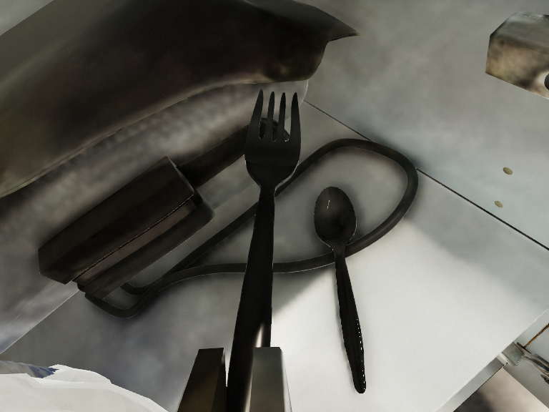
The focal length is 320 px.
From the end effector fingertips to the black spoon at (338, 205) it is 17.9 centimeters.
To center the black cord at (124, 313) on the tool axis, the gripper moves 11.6 centimeters left and 6.0 centimeters down.
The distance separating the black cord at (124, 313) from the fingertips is 22.1 centimeters.
